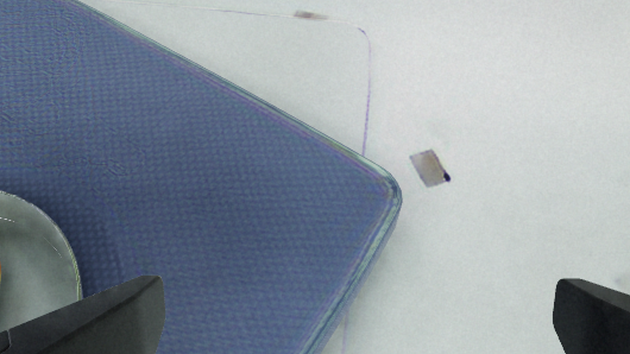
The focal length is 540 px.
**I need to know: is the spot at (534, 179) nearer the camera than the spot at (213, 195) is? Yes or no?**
no

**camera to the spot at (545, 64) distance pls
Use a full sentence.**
The spot at (545, 64) lies at roughly 18.6 inches from the camera.

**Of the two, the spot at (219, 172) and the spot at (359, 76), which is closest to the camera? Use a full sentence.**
Comparing the spot at (219, 172) with the spot at (359, 76), the nearer to the camera is the spot at (219, 172).

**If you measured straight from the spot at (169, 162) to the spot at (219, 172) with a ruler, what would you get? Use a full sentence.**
From the spot at (169, 162) to the spot at (219, 172) it is 1.4 inches.

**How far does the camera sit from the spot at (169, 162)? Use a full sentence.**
By my estimate, the spot at (169, 162) is 14.1 inches from the camera.

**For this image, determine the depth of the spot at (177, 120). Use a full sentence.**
Looking through the camera, the spot at (177, 120) is about 14.9 inches away.

